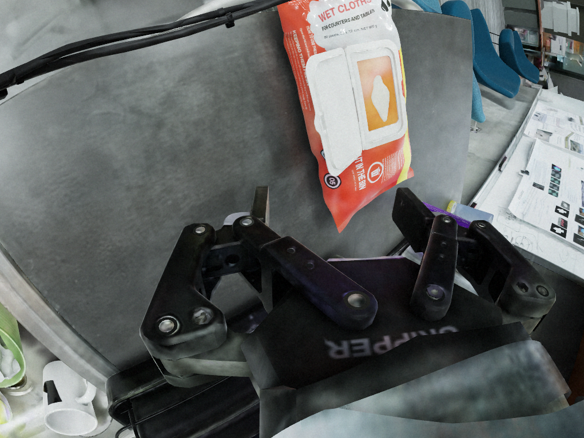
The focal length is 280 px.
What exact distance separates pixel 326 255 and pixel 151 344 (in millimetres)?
354

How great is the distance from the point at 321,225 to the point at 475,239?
26.2 cm

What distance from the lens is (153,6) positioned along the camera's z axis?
2.375 feet

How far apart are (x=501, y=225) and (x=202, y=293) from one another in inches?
47.94

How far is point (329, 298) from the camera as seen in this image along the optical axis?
0.240ft

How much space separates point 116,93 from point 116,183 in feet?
0.231

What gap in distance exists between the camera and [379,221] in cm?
46.6

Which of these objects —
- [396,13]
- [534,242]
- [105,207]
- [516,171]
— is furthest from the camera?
[516,171]

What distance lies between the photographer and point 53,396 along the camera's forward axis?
252 millimetres

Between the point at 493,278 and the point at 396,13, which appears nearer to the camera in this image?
the point at 493,278

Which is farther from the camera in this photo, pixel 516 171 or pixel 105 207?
pixel 516 171

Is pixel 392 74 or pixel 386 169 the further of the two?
pixel 386 169

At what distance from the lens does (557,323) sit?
44.4 centimetres

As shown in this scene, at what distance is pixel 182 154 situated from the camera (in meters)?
0.220

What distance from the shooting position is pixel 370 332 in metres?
0.070

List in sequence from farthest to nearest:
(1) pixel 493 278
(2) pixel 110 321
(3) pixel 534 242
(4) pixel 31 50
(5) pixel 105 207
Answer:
(3) pixel 534 242, (4) pixel 31 50, (2) pixel 110 321, (5) pixel 105 207, (1) pixel 493 278

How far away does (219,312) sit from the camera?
7.2cm

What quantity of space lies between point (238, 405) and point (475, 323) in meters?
0.218

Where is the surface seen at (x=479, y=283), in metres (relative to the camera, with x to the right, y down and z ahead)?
(0.088, 0.031, 0.112)

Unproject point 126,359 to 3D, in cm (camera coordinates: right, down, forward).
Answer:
(-18.6, 16.3, 25.8)

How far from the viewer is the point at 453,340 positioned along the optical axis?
39 millimetres

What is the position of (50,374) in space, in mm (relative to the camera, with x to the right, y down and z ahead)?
(-376, 255, 285)

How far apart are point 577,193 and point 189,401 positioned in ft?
5.747
